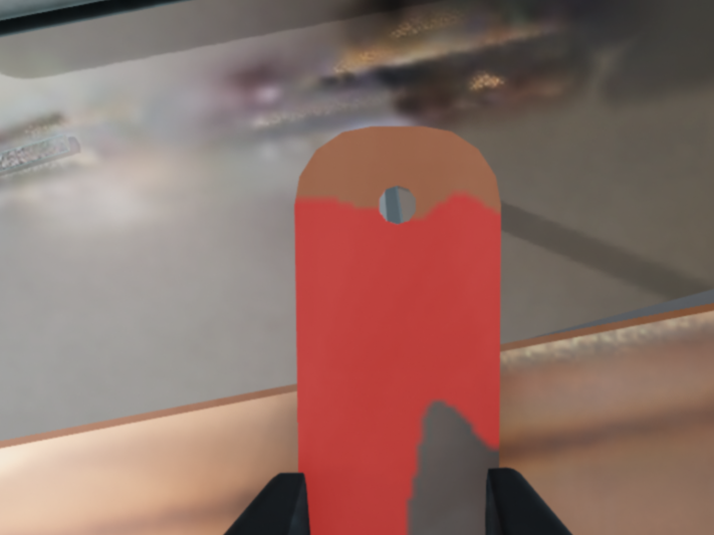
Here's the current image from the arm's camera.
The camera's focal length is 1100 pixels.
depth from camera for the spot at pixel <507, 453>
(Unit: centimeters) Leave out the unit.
16.2
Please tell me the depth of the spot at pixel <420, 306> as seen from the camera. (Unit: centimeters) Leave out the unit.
11.4
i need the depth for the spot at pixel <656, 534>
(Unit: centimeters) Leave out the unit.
16.2
